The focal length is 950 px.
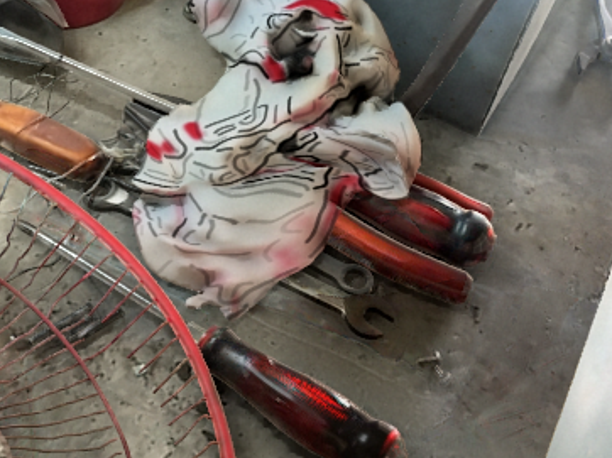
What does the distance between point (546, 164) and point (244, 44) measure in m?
0.204

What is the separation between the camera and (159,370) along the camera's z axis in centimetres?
45.3

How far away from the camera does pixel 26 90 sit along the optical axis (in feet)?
1.827

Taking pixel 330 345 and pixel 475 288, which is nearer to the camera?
pixel 330 345

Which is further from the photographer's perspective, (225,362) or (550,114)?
(550,114)

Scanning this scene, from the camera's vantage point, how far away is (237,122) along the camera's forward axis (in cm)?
49.1

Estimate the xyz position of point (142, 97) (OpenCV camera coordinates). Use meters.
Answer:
(-0.090, -0.073, 0.527)

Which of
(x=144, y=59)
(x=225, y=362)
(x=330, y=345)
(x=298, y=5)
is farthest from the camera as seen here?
(x=144, y=59)

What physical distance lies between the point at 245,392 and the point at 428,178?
0.177m

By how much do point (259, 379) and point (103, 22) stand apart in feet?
0.939

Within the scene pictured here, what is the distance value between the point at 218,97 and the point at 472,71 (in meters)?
0.154

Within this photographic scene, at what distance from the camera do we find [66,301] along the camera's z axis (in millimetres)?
469

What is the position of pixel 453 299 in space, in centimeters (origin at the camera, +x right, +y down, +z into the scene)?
(7.8, 3.7, 49.9)

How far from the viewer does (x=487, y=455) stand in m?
0.453

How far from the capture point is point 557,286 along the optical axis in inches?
20.78

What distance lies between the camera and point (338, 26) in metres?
0.511

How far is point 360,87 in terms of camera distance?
528mm
